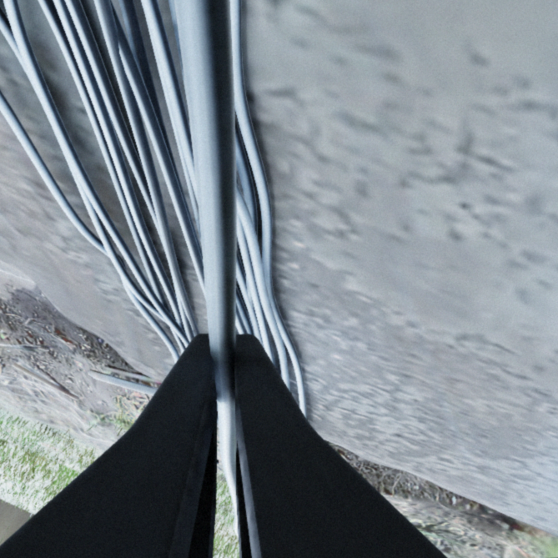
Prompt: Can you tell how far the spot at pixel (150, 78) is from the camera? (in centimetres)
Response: about 18.9cm

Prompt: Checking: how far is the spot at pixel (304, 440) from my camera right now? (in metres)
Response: about 0.076m

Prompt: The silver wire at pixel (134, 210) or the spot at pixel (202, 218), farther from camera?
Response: the silver wire at pixel (134, 210)

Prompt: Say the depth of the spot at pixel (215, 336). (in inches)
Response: about 3.6in

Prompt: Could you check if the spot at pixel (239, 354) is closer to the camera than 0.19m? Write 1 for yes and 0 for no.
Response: 1

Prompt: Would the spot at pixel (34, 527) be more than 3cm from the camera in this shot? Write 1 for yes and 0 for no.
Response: 1

